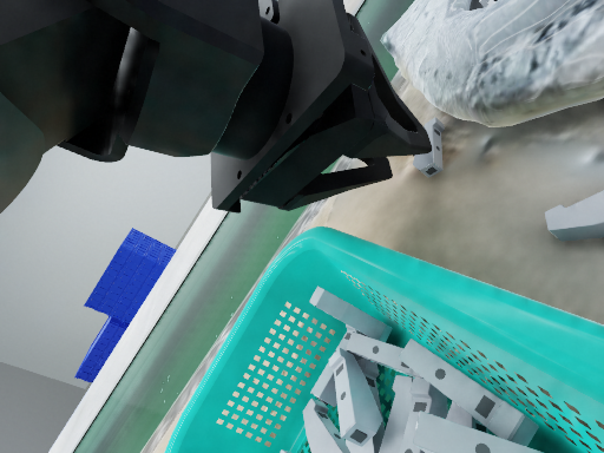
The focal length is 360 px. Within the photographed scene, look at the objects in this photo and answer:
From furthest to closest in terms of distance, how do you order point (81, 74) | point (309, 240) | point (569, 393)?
point (309, 240)
point (81, 74)
point (569, 393)

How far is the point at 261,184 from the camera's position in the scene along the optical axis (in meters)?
0.16

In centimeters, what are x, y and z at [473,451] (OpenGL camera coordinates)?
(4.2, -5.4, -8.7)

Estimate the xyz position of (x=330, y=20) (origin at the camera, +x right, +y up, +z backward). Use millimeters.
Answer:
(9, 67, -116)

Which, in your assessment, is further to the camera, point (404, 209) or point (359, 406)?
point (404, 209)

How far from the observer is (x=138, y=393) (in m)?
0.60

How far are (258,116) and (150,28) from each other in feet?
0.15

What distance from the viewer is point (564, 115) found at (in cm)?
15.4

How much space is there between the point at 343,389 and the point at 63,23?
148mm

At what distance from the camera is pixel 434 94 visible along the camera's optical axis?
211 mm

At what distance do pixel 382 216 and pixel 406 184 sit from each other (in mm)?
25

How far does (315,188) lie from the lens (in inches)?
6.98

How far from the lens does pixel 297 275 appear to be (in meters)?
0.19

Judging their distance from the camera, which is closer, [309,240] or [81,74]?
[81,74]

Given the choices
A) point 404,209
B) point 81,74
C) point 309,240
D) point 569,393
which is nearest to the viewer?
point 569,393

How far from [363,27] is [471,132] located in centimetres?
48.1

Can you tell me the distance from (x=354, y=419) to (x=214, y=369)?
0.09 m

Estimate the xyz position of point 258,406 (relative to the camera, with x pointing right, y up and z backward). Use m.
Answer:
(-0.023, -0.095, -0.190)

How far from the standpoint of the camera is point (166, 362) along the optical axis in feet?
1.80

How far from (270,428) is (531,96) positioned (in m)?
0.20

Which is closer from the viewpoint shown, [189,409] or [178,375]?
[189,409]

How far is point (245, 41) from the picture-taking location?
10.4cm

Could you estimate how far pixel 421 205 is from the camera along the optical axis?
20.5cm
